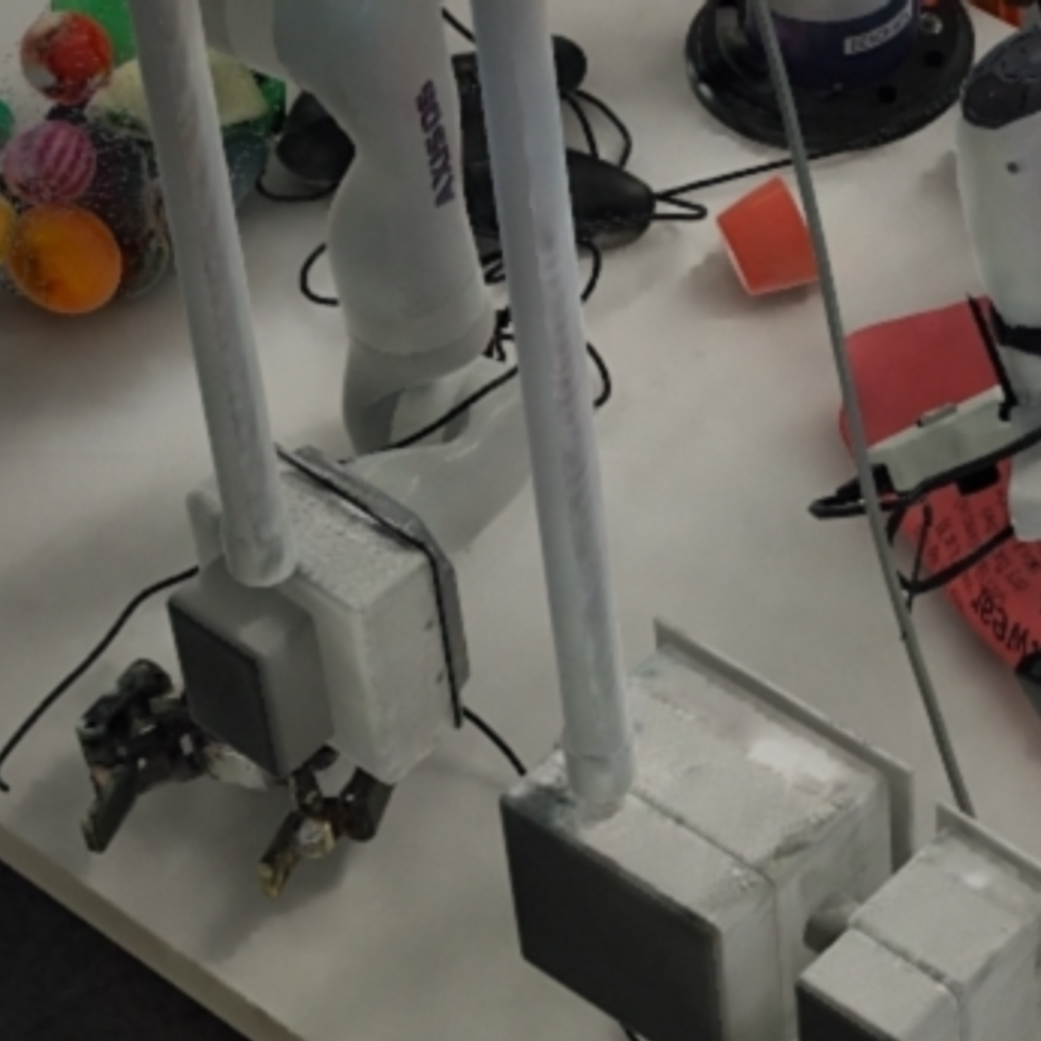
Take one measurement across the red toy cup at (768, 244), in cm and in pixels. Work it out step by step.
Physical span ≈ 5.3 cm
Opposite edges: (744, 195), (789, 285)
Span in the image = sqrt((789 - 744)^2 + (285 - 195)^2) = 101 px
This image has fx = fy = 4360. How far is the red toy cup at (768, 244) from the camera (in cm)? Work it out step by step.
Distance from the camera = focal length * physical span / span in the image = 4360 * 5.3 / 101 = 228.8 cm
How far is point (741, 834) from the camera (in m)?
1.590
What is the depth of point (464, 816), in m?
2.088
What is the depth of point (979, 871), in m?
1.573
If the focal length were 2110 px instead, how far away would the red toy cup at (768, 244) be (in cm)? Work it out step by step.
Distance from the camera = focal length * physical span / span in the image = 2110 * 5.3 / 101 = 110.7 cm
